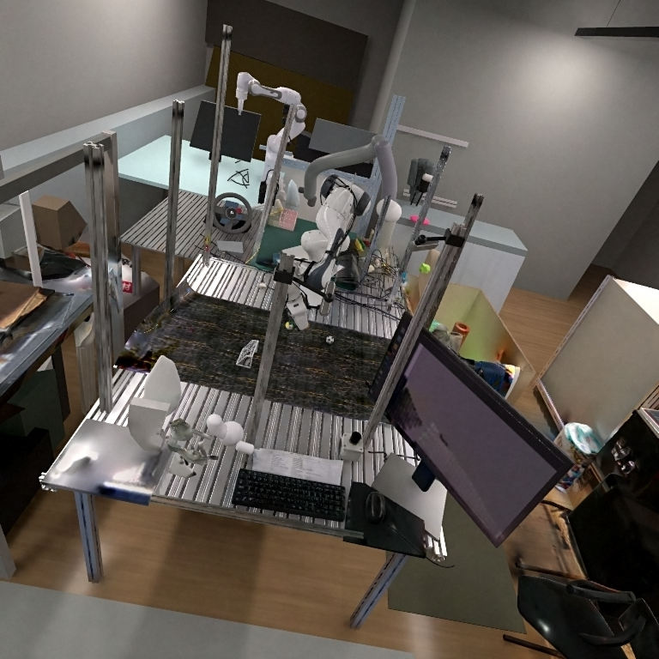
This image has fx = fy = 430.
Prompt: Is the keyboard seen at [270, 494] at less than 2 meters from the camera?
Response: Yep

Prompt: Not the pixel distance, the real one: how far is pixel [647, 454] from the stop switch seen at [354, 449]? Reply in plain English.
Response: The 3D distance between pixel [647, 454] and the stop switch seen at [354, 449] comes to 1.66 meters.

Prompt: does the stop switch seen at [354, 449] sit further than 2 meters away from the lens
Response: Nope

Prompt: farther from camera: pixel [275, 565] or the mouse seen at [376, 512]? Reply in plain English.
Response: Comparing how far pixel [275, 565] and the mouse seen at [376, 512] are from the camera, the farther is pixel [275, 565].

